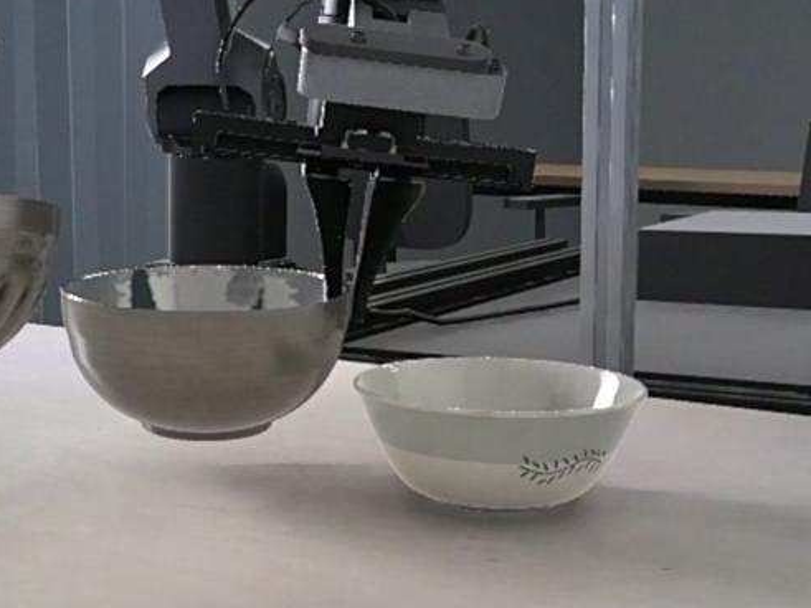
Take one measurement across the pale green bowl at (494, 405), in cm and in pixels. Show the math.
Actual span ≈ 10.8 cm
Edges: (374, 434), (625, 434)
Apparent span = 625 - 374 = 251 px
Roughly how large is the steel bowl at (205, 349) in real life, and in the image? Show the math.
Actual span ≈ 12.5 cm
Edges: (73, 352), (340, 352)
Apparent span = 340 - 73 = 267 px
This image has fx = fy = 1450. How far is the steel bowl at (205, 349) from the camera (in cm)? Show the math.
Distance from the camera = focal length * actual span / apparent span = 1450 * 12.5 / 267 = 67.9 cm
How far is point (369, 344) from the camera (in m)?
1.18
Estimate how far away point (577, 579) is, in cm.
55.3
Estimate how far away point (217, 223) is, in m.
1.08
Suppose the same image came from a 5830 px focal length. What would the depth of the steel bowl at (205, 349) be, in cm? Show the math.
Distance from the camera = focal length * actual span / apparent span = 5830 * 12.5 / 267 = 272.9 cm
